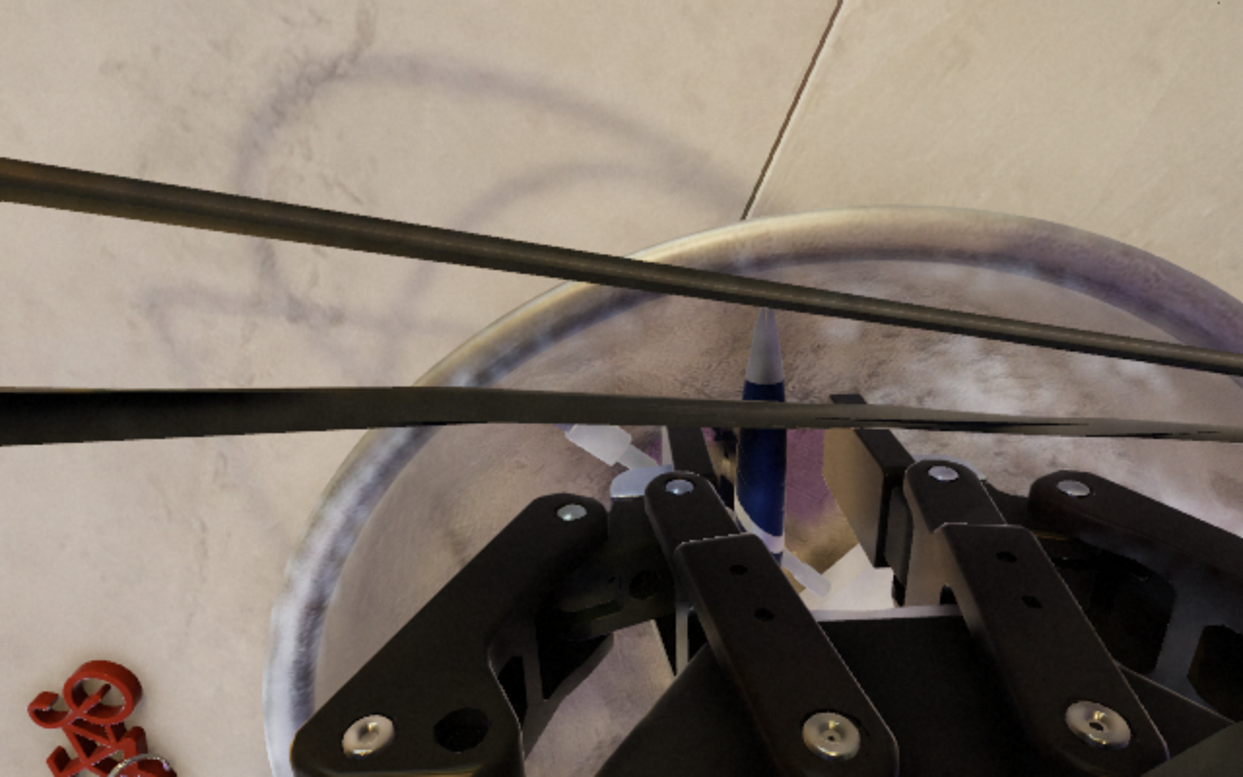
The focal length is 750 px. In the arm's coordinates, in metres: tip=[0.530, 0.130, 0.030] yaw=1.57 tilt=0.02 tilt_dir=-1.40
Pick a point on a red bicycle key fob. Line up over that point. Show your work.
Red bicycle key fob: pixel (92, 727)
Where the gripper would land: (745, 404)
Offset right in the picture ≈ -0.196 m
Offset up in the picture ≈ -0.099 m
Picture right, in the arm's axes = (cos(yaw), sin(yaw)) = (cos(1.57), sin(1.57)) = (0.001, 1.000)
Picture up, in the arm's axes = (-sin(yaw), cos(yaw)) = (-1.000, 0.001)
Move = offset right × picture right + offset up × picture up = -0.196 × (0.001, 1.000) + (-0.099) × (-1.000, 0.001) = (0.099, -0.196) m
Goal = tip + move = (0.530, 0.130) + (0.099, -0.196) = (0.629, -0.066) m
Length of the move = √(0.099² + (-0.196)²) = 0.220 m
Lined up to begin with (within 0.02 m)? 0.220 ≥ 0.02, so no
